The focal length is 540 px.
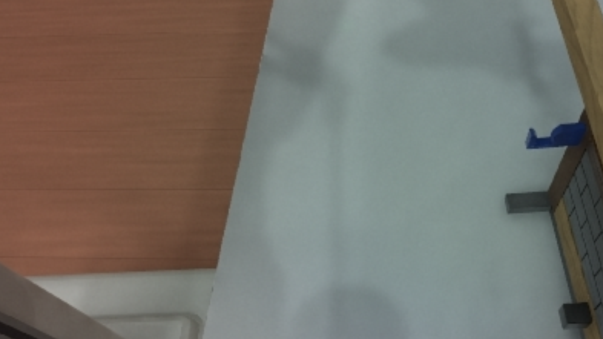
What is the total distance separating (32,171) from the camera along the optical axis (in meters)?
1.510

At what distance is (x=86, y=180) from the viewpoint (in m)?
1.463

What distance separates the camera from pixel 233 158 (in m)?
1.421

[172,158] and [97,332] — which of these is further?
[172,158]

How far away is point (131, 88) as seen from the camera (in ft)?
5.313

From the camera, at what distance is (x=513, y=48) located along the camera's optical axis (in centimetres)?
50.9

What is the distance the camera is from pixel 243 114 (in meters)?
1.497

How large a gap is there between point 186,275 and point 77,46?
3.634 feet

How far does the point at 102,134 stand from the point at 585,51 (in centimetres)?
153.3

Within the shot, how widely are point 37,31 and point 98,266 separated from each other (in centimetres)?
91.5

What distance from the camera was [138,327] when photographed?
0.853 metres

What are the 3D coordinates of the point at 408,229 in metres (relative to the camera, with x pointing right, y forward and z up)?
(0.087, 0.426, -0.048)

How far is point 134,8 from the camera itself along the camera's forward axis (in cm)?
181.4

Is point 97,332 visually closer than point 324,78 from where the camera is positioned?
No

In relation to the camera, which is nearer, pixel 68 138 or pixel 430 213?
pixel 430 213

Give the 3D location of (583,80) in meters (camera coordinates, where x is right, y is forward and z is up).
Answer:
(0.077, 0.140, 0.024)

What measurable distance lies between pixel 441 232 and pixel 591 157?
0.136 meters

